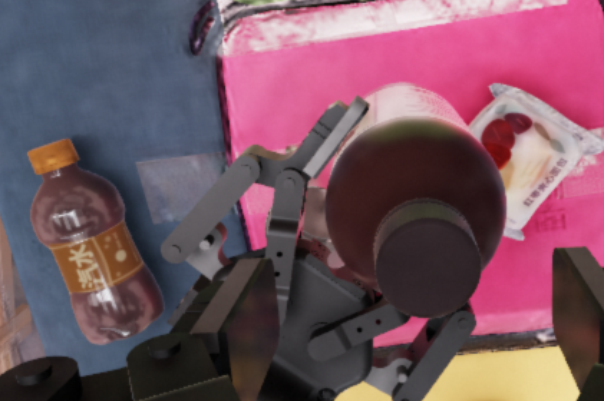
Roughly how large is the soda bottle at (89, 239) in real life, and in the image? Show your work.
Real size ≈ 13.6 cm
Edges: (56, 169), (135, 334)
Size in pixels = √((135 − 56)² + (334 − 169)²) = 183 px
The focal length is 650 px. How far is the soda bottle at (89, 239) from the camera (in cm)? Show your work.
Depth = focal length × real size ÷ size in pixels = 650 × 13.6 ÷ 183 = 48.3 cm
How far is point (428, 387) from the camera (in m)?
0.30
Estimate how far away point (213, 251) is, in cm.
28.7
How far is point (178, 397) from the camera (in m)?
0.09
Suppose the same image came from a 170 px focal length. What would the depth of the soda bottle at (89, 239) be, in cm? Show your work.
Depth = focal length × real size ÷ size in pixels = 170 × 13.6 ÷ 183 = 12.6 cm
